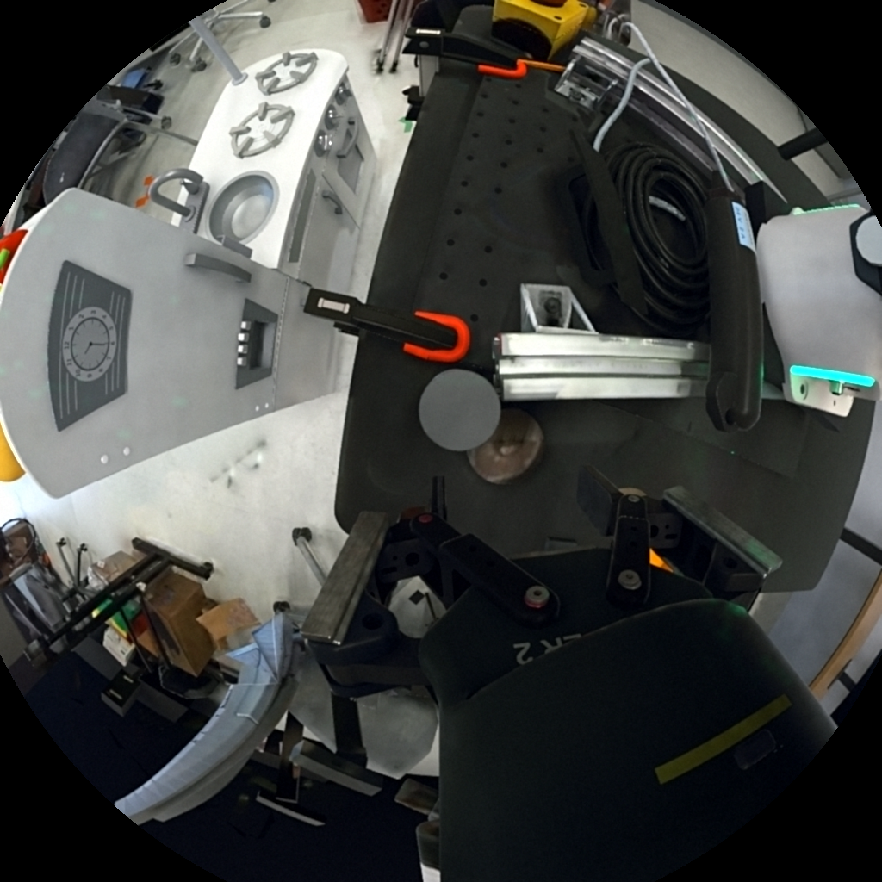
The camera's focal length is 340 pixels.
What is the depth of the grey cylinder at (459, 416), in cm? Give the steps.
True size ≈ 4.4 cm
Edge pixels: (459, 369), (459, 451)
Size in the image = 451 - 369 = 82 px
Depth = focal length · true size / size in the image = 340 · 4.4 / 82 = 18.2 cm
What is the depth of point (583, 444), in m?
0.250
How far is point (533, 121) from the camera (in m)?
0.178
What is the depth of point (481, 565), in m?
0.088
